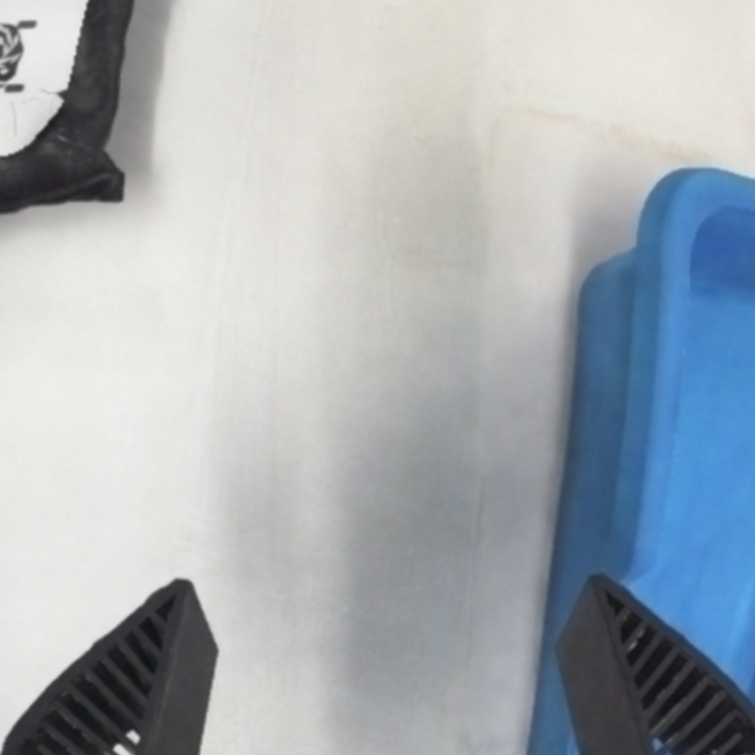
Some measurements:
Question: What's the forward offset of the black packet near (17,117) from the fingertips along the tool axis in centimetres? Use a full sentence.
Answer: For the fingertips to be even with the black packet near (17,117), the arm must advance 8.0 cm.

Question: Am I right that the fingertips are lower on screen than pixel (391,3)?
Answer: Yes.

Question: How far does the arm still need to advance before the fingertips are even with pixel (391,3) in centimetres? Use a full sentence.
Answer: The gripper's remaining advance to be level with pixel (391,3) is 16.6 cm.

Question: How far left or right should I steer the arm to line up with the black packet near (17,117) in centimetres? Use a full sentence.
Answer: The off-center distance of the black packet near (17,117) from the gripper centerline is 10.1 cm to the left.

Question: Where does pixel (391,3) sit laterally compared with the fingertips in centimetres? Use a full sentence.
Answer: Measured left/right from the fingertips, pixel (391,3) sits 0.5 cm to the right.

